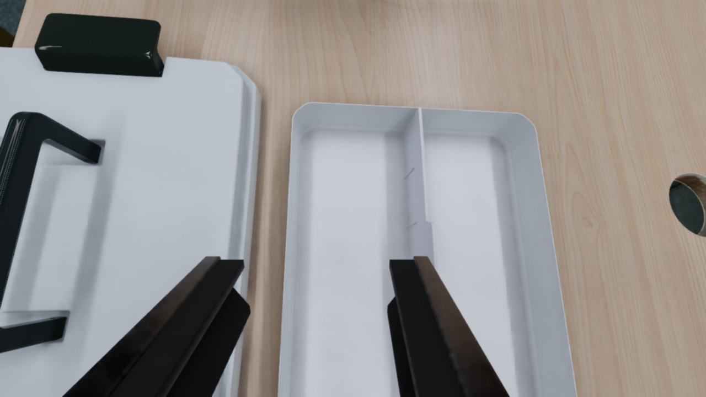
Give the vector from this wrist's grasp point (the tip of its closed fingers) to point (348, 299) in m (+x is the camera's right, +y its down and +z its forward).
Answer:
(0.009, 0.037, 0.095)

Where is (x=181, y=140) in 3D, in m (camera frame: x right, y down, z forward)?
(-0.103, -0.035, 0.182)

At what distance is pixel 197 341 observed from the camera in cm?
6.6

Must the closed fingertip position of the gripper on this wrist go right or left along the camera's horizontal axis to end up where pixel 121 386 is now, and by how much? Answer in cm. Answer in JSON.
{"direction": "left", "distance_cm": 2.9}

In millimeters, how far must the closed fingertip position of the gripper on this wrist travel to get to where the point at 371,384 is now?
122

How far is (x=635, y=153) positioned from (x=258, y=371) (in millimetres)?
321

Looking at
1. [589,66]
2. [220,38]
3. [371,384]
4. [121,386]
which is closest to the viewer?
[121,386]

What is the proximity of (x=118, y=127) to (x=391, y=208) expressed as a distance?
0.577 ft

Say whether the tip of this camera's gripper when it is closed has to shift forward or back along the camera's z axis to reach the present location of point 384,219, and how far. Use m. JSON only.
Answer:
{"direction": "forward", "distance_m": 0.110}

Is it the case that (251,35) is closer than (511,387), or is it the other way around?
(511,387)

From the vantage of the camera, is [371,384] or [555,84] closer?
[371,384]

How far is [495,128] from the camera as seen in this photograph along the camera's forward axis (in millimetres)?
217

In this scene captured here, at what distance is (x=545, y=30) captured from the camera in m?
0.264

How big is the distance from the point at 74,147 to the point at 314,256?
0.144 m

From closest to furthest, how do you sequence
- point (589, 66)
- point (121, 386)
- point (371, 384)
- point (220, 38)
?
1. point (121, 386)
2. point (371, 384)
3. point (220, 38)
4. point (589, 66)

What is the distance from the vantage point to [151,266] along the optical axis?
164 millimetres

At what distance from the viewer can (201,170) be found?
17.9 centimetres

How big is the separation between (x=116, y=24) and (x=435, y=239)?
0.229 metres

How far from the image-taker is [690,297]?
21.9 cm

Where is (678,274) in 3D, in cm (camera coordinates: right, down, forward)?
(23.8, 5.5, 22.2)

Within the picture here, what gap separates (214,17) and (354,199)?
0.589 ft

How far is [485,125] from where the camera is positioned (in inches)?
8.42

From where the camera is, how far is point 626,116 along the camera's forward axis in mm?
251

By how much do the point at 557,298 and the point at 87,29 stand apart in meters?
0.320

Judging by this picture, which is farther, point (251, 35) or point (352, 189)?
point (251, 35)

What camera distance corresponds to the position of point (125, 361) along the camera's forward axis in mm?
57

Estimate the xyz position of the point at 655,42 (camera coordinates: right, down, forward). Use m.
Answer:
(0.272, -0.140, 0.273)
